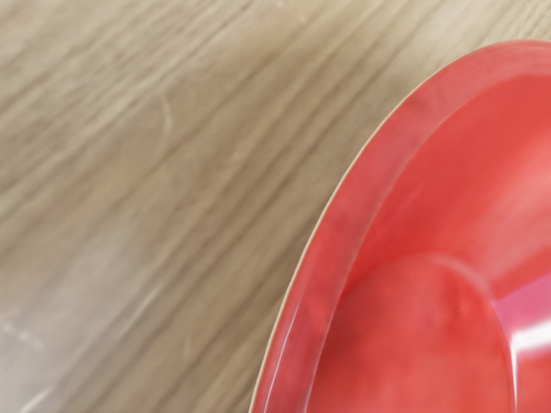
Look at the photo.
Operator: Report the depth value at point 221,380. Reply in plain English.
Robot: From the look of it, point 221,380 is 0.130 m from the camera.
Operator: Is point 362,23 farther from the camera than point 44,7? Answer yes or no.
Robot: Yes
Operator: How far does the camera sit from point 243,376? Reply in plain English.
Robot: The estimated depth of point 243,376 from the camera is 0.133 m.
